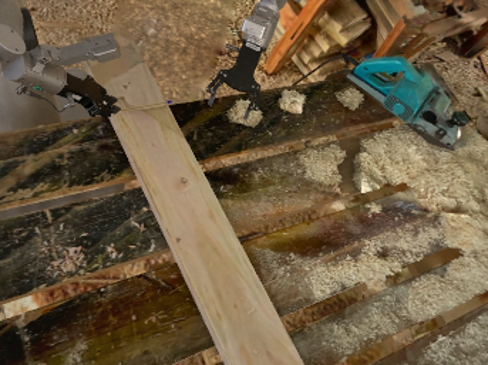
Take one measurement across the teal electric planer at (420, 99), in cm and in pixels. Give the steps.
Actual span ≈ 36.7 cm
Edges: (362, 57), (463, 130)
Span in the image = √((463 - 362)² + (130 - 57)²) = 125 px
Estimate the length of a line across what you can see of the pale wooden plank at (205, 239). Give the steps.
Actual span ≈ 13.4 cm
Edges: (174, 256), (231, 226)
Span in the image = √((231 - 174)² + (256 - 226)²) = 64 px
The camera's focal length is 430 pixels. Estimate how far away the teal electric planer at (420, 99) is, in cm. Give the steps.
Depth = focal length × actual span / span in the image = 430 × 36.7 / 125 = 126.2 cm
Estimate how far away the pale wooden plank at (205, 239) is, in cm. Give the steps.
Depth = focal length × actual span / span in the image = 430 × 13.4 / 64 = 90.0 cm
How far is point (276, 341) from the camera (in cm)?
84.4
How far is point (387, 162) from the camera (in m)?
1.188
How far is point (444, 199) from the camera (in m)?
1.173
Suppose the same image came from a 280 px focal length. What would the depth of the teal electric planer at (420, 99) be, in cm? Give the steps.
Depth = focal length × actual span / span in the image = 280 × 36.7 / 125 = 82.2 cm
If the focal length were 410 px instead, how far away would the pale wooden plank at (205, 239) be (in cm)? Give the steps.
Depth = focal length × actual span / span in the image = 410 × 13.4 / 64 = 85.8 cm
